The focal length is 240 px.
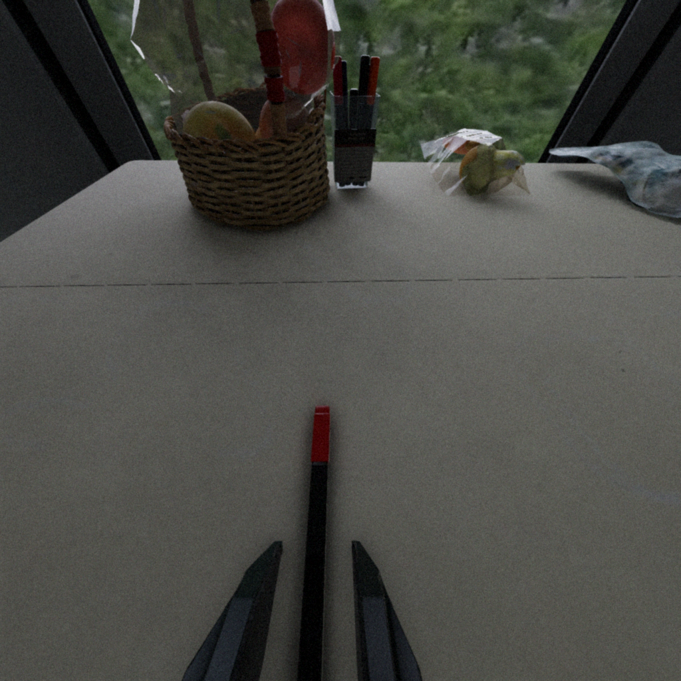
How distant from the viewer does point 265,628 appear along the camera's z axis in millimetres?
85

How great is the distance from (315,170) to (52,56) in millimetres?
1405

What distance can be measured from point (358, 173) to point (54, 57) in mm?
1393

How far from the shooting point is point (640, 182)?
15.45 inches

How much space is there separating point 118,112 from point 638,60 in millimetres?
2006

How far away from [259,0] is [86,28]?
125.0cm

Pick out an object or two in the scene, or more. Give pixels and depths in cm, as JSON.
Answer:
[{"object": "red marker cap", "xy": [317, 453], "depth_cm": 14.5}, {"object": "wicker basket", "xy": [279, 175], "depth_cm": 29.0}, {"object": "clear bag", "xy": [498, 169], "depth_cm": 38.3}, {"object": "black marker", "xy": [310, 618], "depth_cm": 10.4}, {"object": "crumpled plastic bag", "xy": [638, 163], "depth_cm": 40.5}]

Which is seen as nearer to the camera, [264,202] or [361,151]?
[264,202]

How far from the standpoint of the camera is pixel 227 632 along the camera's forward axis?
69 millimetres

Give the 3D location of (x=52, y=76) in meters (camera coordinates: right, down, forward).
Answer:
(-1.071, -0.982, 0.900)

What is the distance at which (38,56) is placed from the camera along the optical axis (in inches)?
33.81

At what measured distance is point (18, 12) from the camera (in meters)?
0.81

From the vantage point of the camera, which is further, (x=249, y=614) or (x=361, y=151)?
(x=361, y=151)

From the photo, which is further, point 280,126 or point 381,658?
point 280,126

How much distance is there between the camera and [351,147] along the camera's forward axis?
14.76 inches

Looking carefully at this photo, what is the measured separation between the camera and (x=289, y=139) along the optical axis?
274mm

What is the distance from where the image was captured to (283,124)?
0.26 metres

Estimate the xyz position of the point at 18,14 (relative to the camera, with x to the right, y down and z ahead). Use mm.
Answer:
(-1068, -1082, 803)
